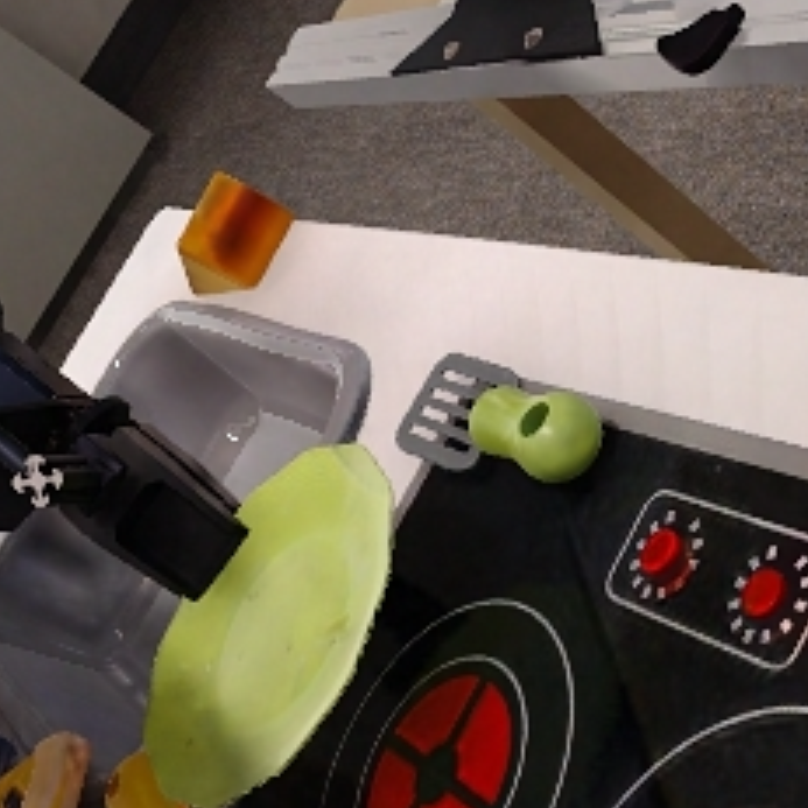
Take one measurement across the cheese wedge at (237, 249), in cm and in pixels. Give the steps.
Real span ≈ 3.6 cm
Edge pixels: (189, 222), (268, 266)
Span in the image = √((268 − 189)² + (266 − 222)²) = 90 px
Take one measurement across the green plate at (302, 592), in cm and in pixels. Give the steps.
Real span ≈ 9.9 cm
Edge pixels: (168, 800), (376, 462)
Span in the image = √((376 − 168)² + (800 − 462)²) = 397 px
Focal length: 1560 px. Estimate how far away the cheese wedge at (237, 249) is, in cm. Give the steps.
Depth = focal length × real span / span in the image = 1560 × 3.6 / 90 = 62.4 cm
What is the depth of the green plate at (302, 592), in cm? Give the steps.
Depth = focal length × real span / span in the image = 1560 × 9.9 / 397 = 38.9 cm
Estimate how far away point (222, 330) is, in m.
0.623
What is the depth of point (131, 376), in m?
0.699
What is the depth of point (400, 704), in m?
0.405
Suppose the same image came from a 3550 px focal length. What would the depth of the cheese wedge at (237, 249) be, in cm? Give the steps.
Depth = focal length × real span / span in the image = 3550 × 3.6 / 90 = 142.0 cm
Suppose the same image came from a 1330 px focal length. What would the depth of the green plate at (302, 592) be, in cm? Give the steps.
Depth = focal length × real span / span in the image = 1330 × 9.9 / 397 = 33.2 cm
